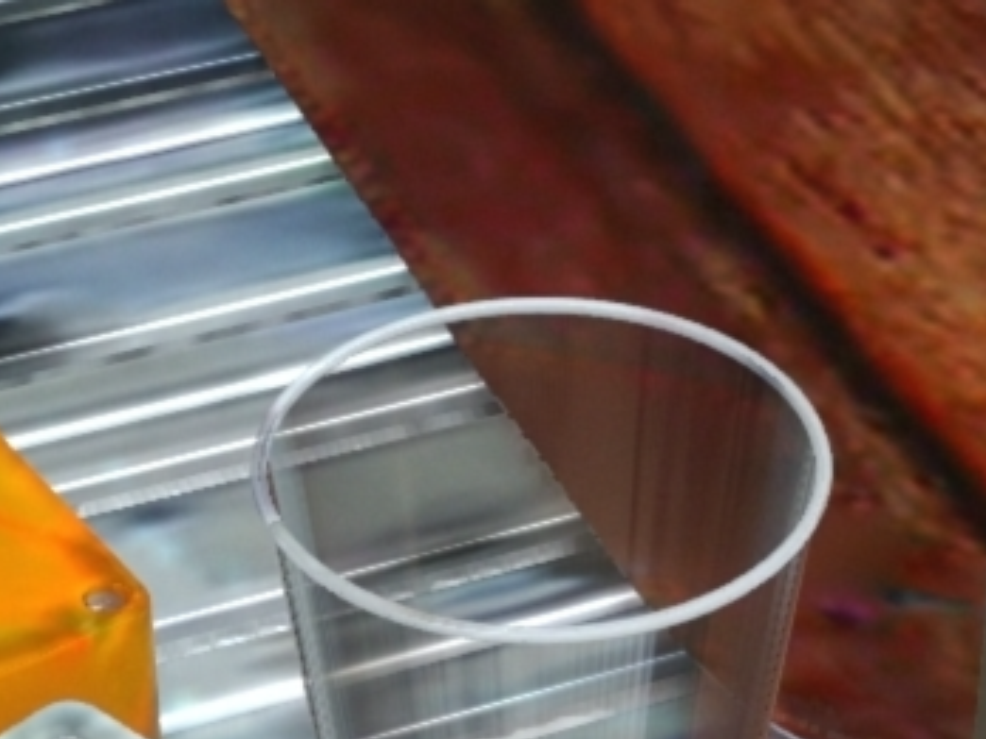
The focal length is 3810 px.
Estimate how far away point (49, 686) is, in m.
0.48
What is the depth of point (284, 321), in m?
0.67
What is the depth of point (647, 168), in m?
0.70
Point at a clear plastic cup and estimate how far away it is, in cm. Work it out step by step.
Location: (570, 641)
Edge pixels: (283, 597), (773, 710)
Size in the image = sqrt((773 - 283)**2 + (710 - 597)**2) = 503 px
True size ~ 6.4 cm
Depth = focal length * true size / size in the image = 3810 * 6.4 / 503 = 48.5 cm
